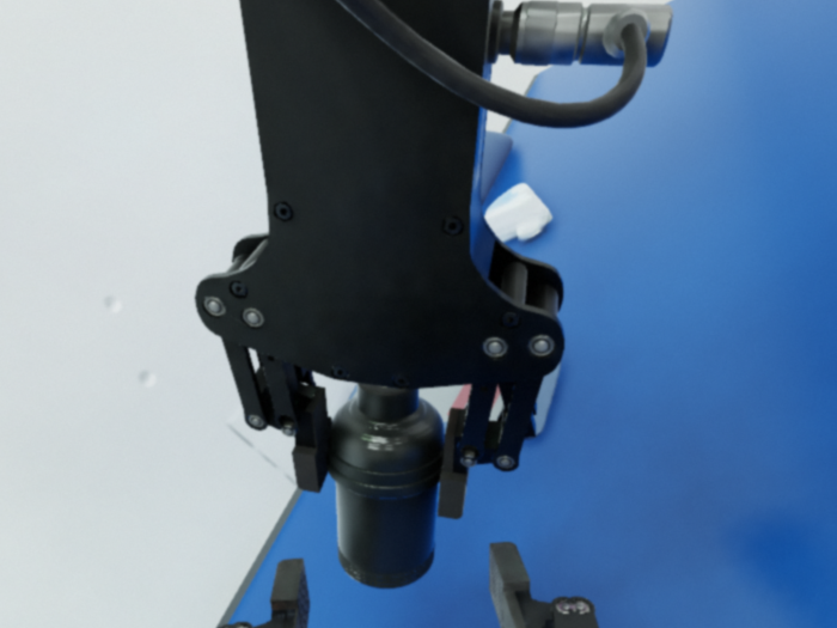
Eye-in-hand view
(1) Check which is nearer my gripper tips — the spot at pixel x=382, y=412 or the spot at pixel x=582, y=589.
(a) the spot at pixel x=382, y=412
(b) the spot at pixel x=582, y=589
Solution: a
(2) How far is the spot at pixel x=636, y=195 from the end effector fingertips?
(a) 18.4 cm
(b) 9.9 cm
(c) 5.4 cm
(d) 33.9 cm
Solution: d
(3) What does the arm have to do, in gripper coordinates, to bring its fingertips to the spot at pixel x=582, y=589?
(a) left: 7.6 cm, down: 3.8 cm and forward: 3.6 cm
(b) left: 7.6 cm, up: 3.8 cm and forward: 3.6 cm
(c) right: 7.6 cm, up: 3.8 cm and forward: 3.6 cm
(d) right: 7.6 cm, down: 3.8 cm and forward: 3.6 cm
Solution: d
